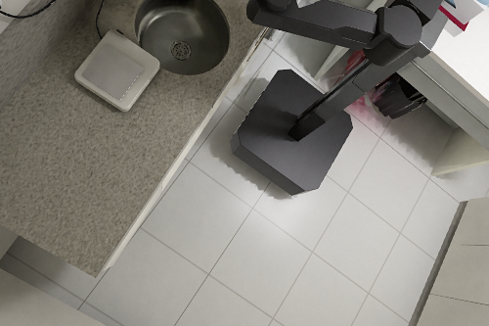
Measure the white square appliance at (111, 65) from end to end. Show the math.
Real size ≈ 20.6 cm
Opposite edges: (92, 51), (143, 90)
Size in pixels = √((143 − 92)² + (90 − 51)²) = 64 px
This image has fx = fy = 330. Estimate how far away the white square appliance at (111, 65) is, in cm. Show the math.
Distance = focal length × real size ÷ size in pixels = 330 × 20.6 ÷ 64 = 106.2 cm
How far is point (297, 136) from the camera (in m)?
1.957
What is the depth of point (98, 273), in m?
1.063
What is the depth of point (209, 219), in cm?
208.9
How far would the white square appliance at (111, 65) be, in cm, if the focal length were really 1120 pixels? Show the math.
Distance = focal length × real size ÷ size in pixels = 1120 × 20.6 ÷ 64 = 360.5 cm
